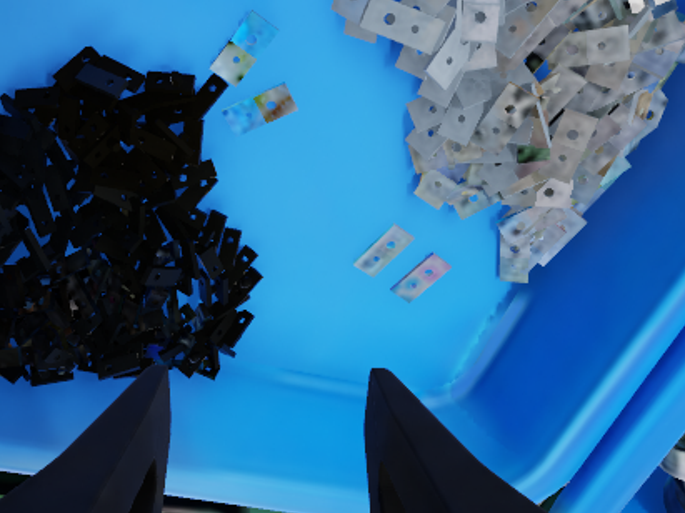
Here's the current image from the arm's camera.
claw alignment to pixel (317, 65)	Right by 0.01m, up by 0.04m.
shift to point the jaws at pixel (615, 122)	Right by 0.07m, up by 0.03m.
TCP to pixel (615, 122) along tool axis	0.05m.
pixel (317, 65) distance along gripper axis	0.05m.
